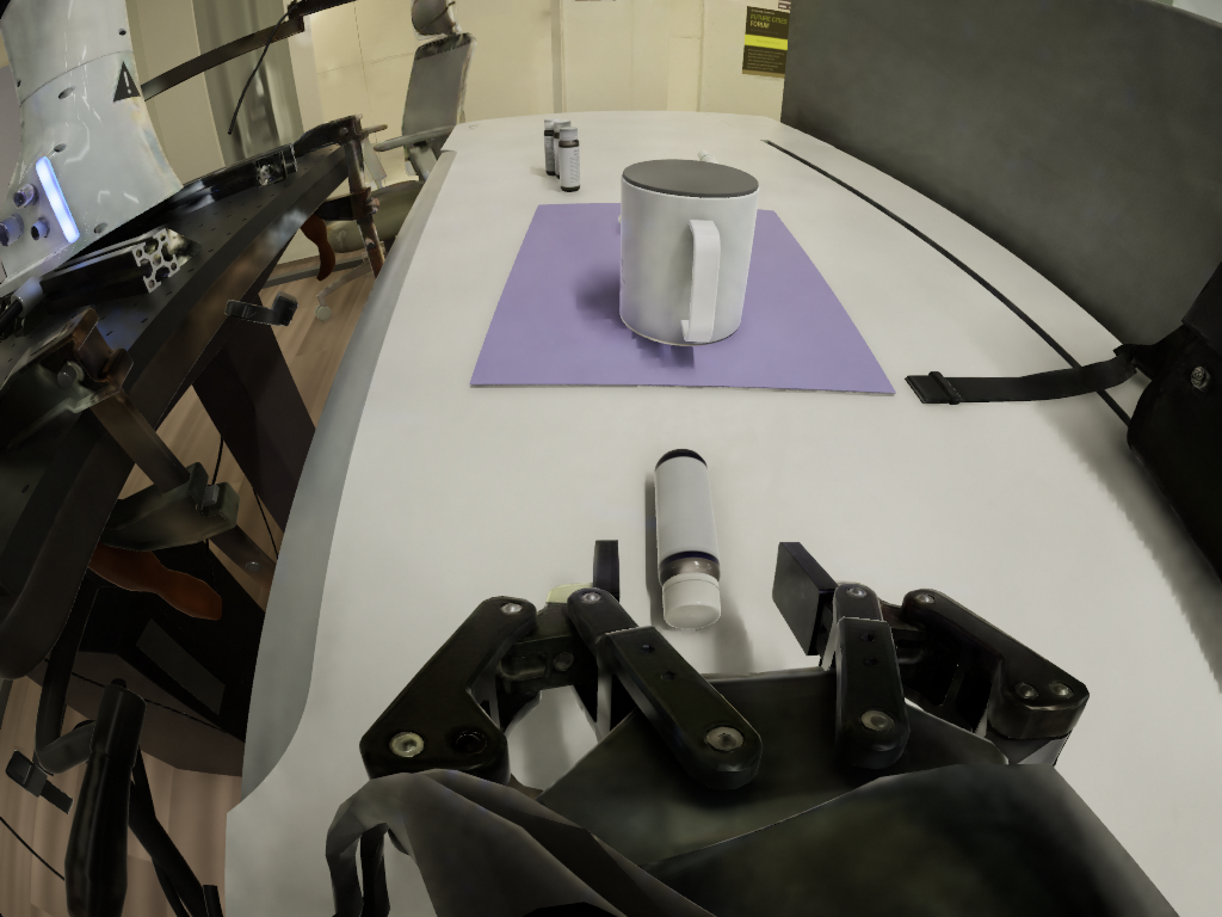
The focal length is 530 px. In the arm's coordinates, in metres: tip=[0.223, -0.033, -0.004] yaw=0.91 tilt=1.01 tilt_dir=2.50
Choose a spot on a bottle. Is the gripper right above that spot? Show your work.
Bottle: at (679, 469)
Spot straight below the gripper: (690, 588)
Error right in the picture ≈ 0.000 m
Error up in the picture ≈ 0.057 m
Picture right, in the arm's axes = (cos(yaw), sin(yaw)) = (cos(0.91), sin(0.91)) = (0.614, 0.790)
Picture up, in the arm's axes = (-sin(yaw), cos(yaw)) = (-0.790, 0.614)
Move = error right · picture right + error up · picture up = 0.000 · (0.614, 0.790) + 0.057 · (-0.790, 0.614) = (-0.045, 0.035) m
New position = tip + move = (0.223, -0.033) + (-0.045, 0.035) = (0.178, 0.002) m
Distance to move = √((-0.045)² + 0.035²) = 0.057 m
Lined up (within 0.02 m)? 0.057 ≥ 0.02, so no
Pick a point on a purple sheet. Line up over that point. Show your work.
Purple sheet: at (530, 326)
Spot straight below the gripper: (690, 588)
Error right in the picture ≈ -0.084 m
Error up in the picture ≈ 0.207 m
Picture right, in the arm's axes = (cos(yaw), sin(yaw)) = (cos(0.91), sin(0.91)) = (0.614, 0.790)
Picture up, in the arm's axes = (-sin(yaw), cos(yaw)) = (-0.790, 0.614)
Move = error right · picture right + error up · picture up = -0.084 · (0.614, 0.790) + 0.207 · (-0.790, 0.614) = (-0.215, 0.061) m
New position = tip + move = (0.223, -0.033) + (-0.215, 0.061) = (0.008, 0.028) m
Distance to move = √((-0.215)² + 0.061²) = 0.223 m
Lined up before the move (within 0.02 m)? 0.223 ≥ 0.02, so no
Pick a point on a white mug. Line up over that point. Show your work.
White mug: at (709, 205)
Spot straight below the gripper: (690, 588)
Error right in the picture ≈ 0.023 m
Error up in the picture ≈ 0.184 m
Picture right, in the arm's axes = (cos(yaw), sin(yaw)) = (cos(0.91), sin(0.91)) = (0.614, 0.790)
Picture up, in the arm's axes = (-sin(yaw), cos(yaw)) = (-0.790, 0.614)
Move = error right · picture right + error up · picture up = 0.023 · (0.614, 0.790) + 0.184 · (-0.790, 0.614) = (-0.131, 0.131) m
New position = tip + move = (0.223, -0.033) + (-0.131, 0.131) = (0.092, 0.098) m
Distance to move = √((-0.131)² + 0.131²) = 0.185 m
Lined up before the move (within 0.02 m)? 0.185 ≥ 0.02, so no
